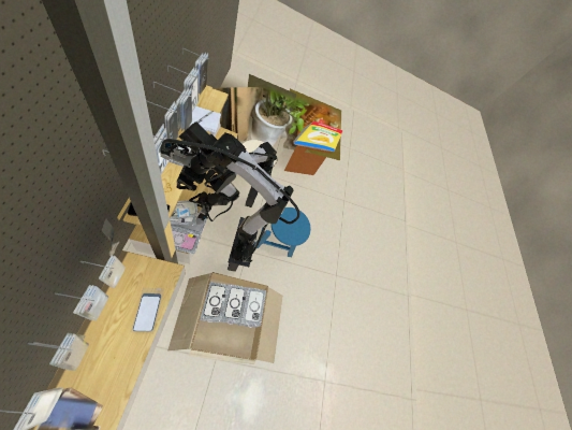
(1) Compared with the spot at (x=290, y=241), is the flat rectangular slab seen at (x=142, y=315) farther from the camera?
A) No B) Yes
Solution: A) No
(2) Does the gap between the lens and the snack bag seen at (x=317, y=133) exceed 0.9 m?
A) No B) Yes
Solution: B) Yes
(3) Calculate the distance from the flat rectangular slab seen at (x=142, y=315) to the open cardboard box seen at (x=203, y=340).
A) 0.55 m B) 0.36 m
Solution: B) 0.36 m
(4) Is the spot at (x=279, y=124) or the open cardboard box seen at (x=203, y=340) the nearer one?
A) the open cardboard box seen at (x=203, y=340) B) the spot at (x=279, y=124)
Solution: A) the open cardboard box seen at (x=203, y=340)
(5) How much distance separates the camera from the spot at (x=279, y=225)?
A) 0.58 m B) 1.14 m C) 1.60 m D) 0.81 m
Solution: C) 1.60 m
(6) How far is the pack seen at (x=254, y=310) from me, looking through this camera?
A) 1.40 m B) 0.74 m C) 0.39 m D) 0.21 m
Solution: A) 1.40 m
